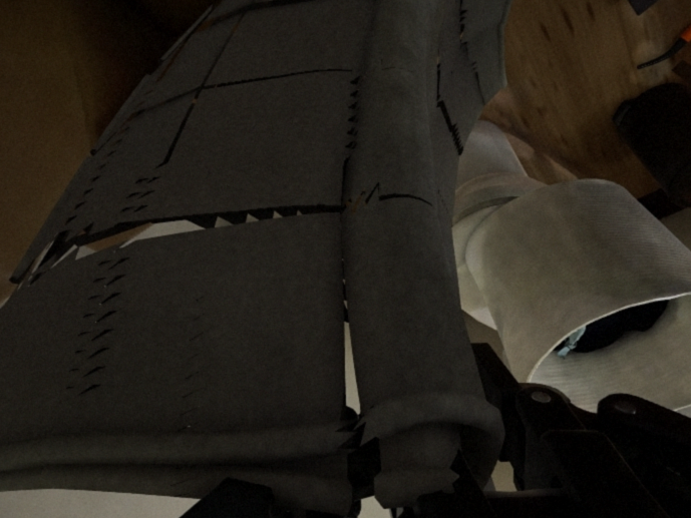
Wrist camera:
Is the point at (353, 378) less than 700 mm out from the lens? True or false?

false

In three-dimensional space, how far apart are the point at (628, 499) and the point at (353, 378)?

1134 mm

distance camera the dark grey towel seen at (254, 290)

117 mm

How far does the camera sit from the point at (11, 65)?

480 mm

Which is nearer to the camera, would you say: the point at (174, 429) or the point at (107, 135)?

the point at (174, 429)

